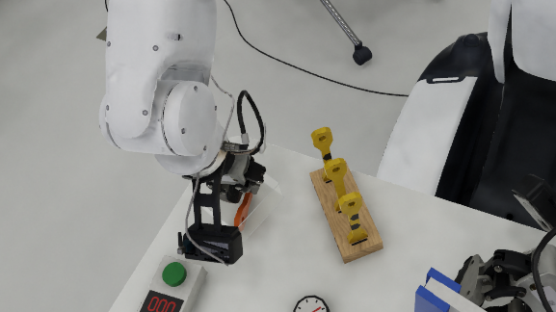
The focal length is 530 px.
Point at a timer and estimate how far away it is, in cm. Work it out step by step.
Location: (179, 288)
Edge pixels: (149, 284), (194, 303)
Size in the image = sqrt((194 - 149)^2 + (303 - 284)^2) = 49 px
True size: about 6.5 cm
Depth = focal length * true size / size in the image = 530 * 6.5 / 49 = 70.3 cm
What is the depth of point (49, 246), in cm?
155.3
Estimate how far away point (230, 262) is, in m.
0.62
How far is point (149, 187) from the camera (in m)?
1.63
